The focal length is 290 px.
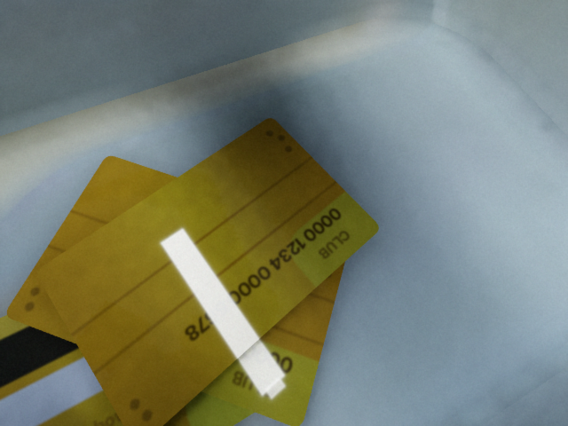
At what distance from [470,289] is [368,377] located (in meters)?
0.043

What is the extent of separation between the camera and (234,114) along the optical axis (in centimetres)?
11.3

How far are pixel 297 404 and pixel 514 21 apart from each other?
0.508ft

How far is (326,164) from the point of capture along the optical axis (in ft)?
0.353

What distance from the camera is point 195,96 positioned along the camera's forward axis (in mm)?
115

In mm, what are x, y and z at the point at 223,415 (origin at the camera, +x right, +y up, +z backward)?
(-16, -53, -77)

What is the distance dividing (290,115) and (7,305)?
0.360 ft

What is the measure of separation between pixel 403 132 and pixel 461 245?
0.047 meters

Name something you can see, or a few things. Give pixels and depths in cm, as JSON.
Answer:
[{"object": "yellow credit card", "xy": [131, 315], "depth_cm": 8.0}]

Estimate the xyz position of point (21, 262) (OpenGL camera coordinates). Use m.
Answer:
(-0.081, -0.015, -0.091)

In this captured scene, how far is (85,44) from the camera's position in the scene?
0.090 meters

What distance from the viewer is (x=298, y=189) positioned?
9.6 cm

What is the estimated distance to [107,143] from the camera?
0.349 ft

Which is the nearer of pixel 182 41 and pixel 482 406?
pixel 482 406

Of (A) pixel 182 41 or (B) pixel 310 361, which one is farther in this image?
(A) pixel 182 41

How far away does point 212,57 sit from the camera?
11.1 cm

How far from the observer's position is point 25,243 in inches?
3.64
